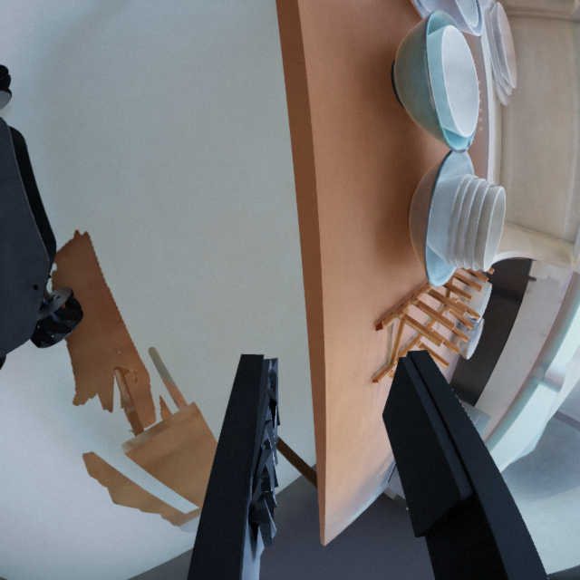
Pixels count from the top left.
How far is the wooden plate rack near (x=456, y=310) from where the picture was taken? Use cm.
Estimated at 34.0 centimetres.
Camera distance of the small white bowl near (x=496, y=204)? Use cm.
The camera is 26.6 centimetres from the small white bowl near (x=496, y=204).
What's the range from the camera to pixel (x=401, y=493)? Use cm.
The camera is 91.9 centimetres from pixel (x=401, y=493).
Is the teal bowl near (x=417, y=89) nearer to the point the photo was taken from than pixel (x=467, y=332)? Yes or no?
yes
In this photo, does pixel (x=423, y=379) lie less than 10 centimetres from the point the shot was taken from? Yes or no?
yes
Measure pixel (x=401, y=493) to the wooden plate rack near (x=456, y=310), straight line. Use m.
The distance is about 1.036 metres.
